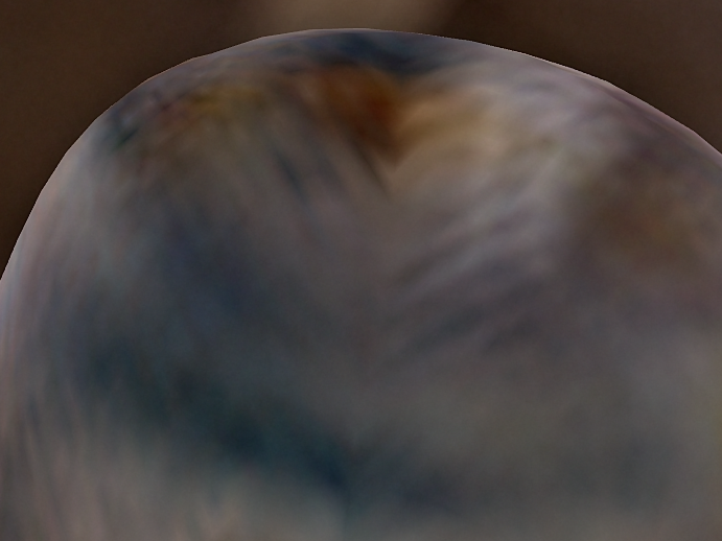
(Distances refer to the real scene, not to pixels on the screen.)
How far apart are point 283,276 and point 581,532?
2.4 centimetres

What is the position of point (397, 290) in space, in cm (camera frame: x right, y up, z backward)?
(0.2, -0.1, -7.2)

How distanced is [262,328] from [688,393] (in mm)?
26

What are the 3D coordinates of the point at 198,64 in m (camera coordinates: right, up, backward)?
(-0.011, 0.014, -0.083)

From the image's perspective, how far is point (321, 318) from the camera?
7.2 cm

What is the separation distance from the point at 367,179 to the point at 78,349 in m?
0.021

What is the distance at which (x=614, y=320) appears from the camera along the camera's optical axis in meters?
0.074

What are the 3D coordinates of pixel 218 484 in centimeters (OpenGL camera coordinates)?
(-0.9, -1.3, -7.5)

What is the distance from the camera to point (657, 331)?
0.244ft

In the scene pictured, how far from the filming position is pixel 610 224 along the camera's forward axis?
0.248 ft

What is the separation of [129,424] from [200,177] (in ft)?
0.053

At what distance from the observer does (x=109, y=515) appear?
0.253ft

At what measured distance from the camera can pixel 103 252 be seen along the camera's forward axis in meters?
0.075

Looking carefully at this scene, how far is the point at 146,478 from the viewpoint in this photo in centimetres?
7.6

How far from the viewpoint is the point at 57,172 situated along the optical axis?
8.6 centimetres

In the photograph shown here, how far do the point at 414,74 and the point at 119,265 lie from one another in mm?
22

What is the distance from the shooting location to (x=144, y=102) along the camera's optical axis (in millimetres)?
82
